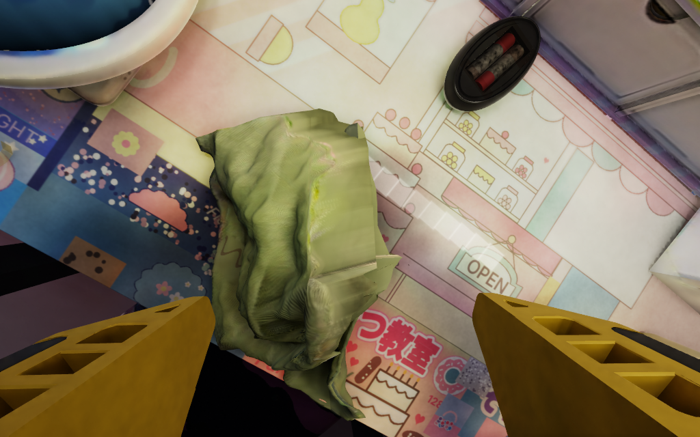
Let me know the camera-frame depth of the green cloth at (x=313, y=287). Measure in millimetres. The green cloth at (x=313, y=287) sits about 127 mm away.
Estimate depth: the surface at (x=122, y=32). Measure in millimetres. 134 mm from the camera.
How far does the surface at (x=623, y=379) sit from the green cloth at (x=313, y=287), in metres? The distance is about 0.105 m.
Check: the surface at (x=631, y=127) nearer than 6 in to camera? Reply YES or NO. NO
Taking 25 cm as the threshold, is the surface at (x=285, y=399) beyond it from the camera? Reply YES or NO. YES
